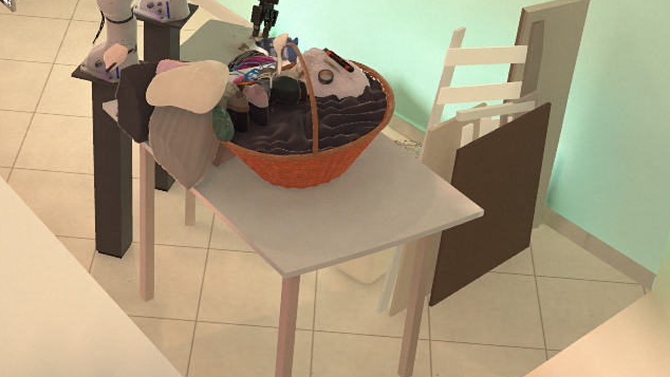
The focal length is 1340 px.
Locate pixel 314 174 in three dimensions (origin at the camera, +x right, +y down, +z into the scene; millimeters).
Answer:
(-68, -45, 4418)

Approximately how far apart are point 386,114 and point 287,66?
1.370 ft

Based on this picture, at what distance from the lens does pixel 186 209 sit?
18.360ft

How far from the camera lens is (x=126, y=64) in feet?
16.071

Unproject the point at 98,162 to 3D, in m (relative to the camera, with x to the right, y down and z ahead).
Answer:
(-0.915, -0.102, 5.177)

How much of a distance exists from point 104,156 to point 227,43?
102.5 cm

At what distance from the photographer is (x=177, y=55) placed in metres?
5.515

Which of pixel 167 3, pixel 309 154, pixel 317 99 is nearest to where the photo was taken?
pixel 309 154

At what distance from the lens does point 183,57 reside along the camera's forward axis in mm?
5814

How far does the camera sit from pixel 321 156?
4303mm

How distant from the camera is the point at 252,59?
17.713 feet

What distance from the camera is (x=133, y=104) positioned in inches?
178.93

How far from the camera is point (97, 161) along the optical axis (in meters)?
5.176

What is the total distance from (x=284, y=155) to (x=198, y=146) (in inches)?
12.57

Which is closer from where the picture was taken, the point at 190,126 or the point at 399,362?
the point at 190,126

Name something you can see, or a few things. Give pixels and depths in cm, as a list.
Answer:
- cream cushion (211,77): 439.9 cm
- wicker basket (330,166): 441.7 cm
- white cloth (313,57): 467.7 cm

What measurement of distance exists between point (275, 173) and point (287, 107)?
283 mm

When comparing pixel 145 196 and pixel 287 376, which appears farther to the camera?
pixel 145 196
